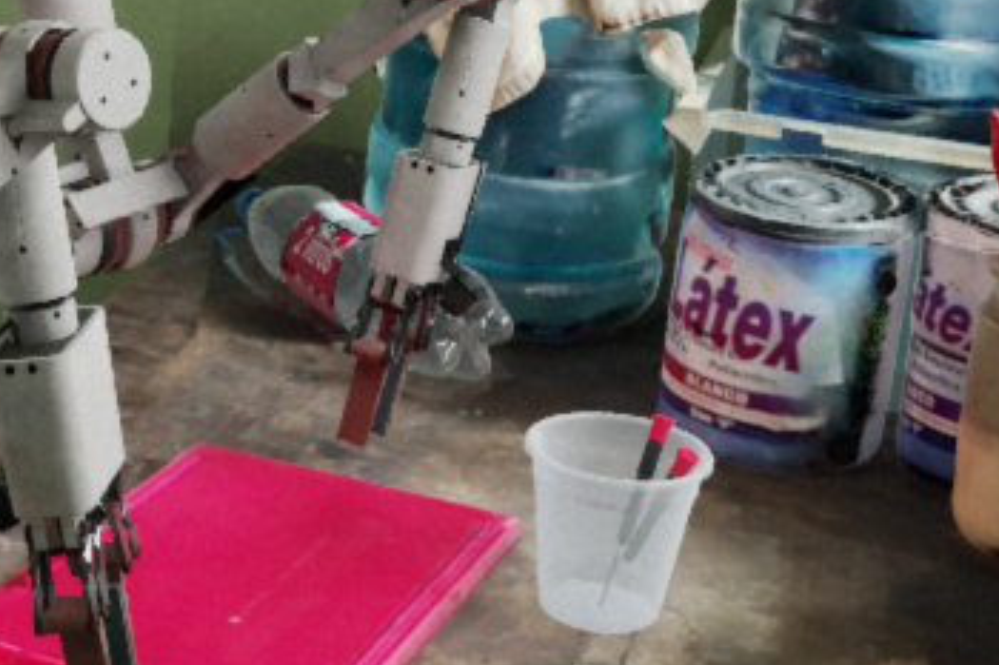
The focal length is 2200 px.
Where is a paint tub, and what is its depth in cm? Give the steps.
Pixel: (800, 386)
Edge pixels: (668, 325), (895, 362)
Apparent size = √((895 - 668)² + (362 - 325)²) = 230 px
Real size ≈ 16.7 cm
Distance from the camera = focal length · real size / apparent size = 2200 · 16.7 / 230 = 159.7 cm
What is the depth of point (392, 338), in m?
1.465
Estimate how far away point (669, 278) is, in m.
2.007
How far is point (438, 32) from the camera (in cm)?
174.7
